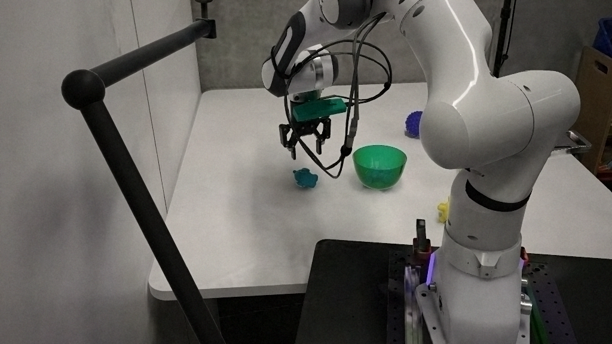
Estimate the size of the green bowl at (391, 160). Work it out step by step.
Real span ≈ 13.6 cm
Opposite edges: (354, 167), (404, 167)
Apparent span = 404 - 354 = 50 px
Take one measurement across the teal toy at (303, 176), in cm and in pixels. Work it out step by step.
Real span ≈ 6.8 cm
Opposite edges: (294, 176), (317, 178)
Apparent span = √((317 - 294)² + (178 - 176)²) = 23 px
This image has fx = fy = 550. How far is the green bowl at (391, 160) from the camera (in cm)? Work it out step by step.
Depth = focal length · real span / apparent span = 550 · 13.6 / 50 = 149.6 cm
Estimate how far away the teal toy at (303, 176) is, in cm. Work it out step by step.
Depth = focal length · real span / apparent span = 550 · 6.8 / 23 = 162.6 cm
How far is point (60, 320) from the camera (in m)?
0.746
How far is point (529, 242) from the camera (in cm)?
131.7
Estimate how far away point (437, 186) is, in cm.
155.1
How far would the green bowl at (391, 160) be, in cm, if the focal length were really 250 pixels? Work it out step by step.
Depth = focal length · real span / apparent span = 250 · 13.6 / 50 = 68.0 cm
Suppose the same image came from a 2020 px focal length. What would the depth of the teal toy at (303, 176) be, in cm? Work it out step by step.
Depth = focal length · real span / apparent span = 2020 · 6.8 / 23 = 597.2 cm
